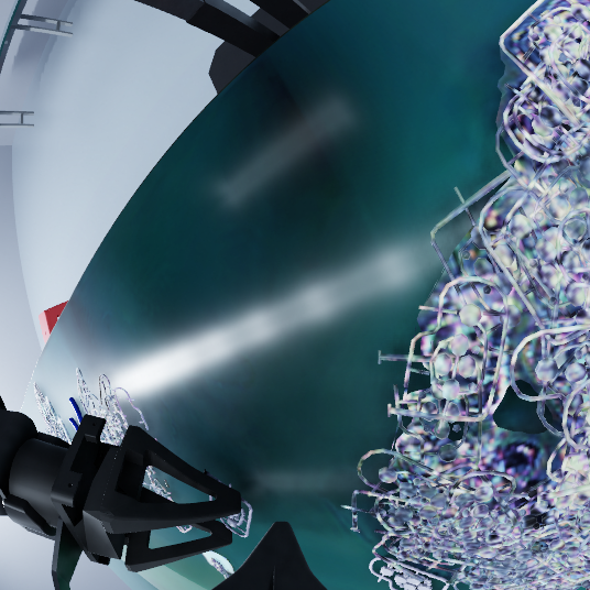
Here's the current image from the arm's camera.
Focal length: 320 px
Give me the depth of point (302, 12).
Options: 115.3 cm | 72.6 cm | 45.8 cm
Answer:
45.8 cm
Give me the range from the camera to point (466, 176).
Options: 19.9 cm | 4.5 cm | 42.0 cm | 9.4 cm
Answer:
9.4 cm
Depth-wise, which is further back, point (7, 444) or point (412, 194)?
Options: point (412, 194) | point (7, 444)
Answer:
point (7, 444)
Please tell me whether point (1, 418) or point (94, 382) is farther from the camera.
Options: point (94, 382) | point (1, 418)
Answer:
point (94, 382)
